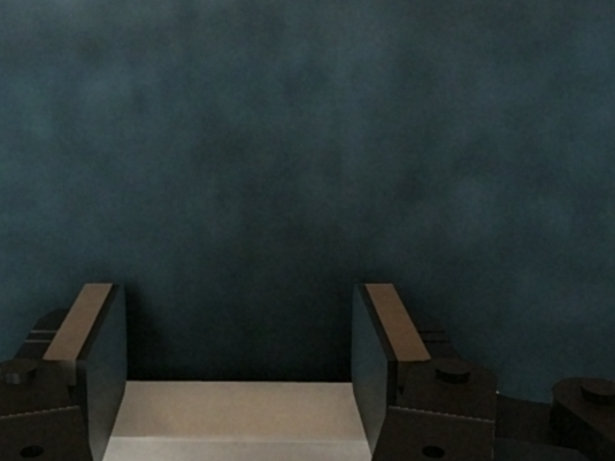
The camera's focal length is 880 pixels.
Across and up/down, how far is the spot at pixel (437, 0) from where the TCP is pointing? 1.4 inches to the right and 2.5 inches up
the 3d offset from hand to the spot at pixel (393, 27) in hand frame 1.1 inches to the right, 2.3 inches up and 0.3 inches forward
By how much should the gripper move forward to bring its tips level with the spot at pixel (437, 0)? 0.3 inches
